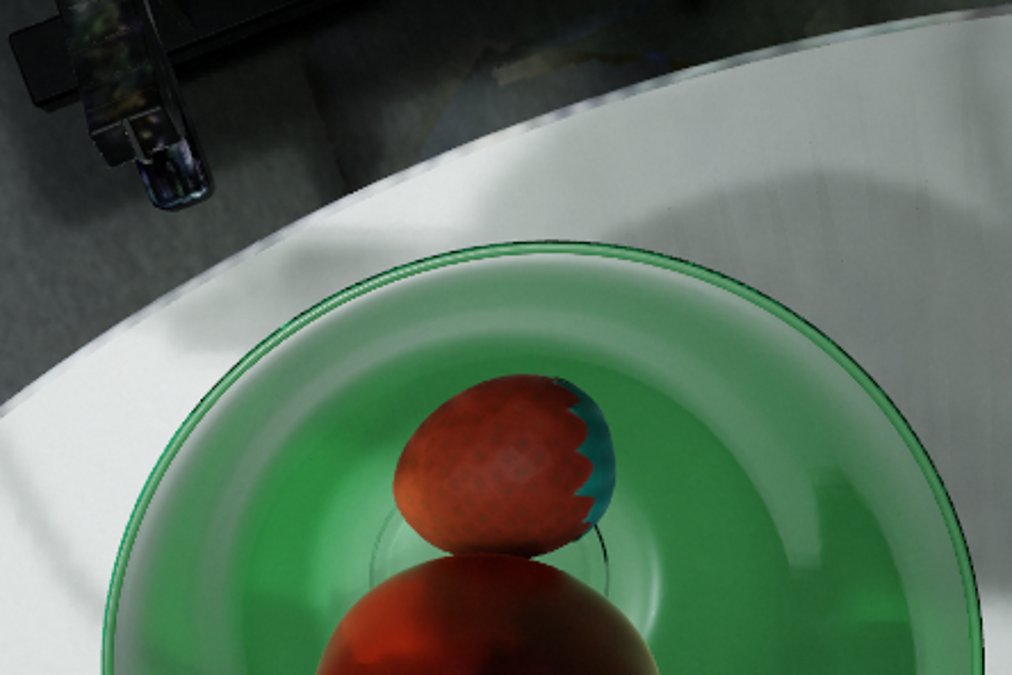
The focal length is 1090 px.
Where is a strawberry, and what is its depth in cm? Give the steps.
Position in the image: (536, 461)
Opposite edges: (396, 466), (614, 466)
Apparent span = 614 - 396 = 218 px
Actual span ≈ 4.7 cm
Depth = focal length · actual span / apparent span = 1090 · 4.7 / 218 = 23.5 cm
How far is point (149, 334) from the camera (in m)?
0.27
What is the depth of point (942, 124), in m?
0.25
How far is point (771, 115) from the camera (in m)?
0.26
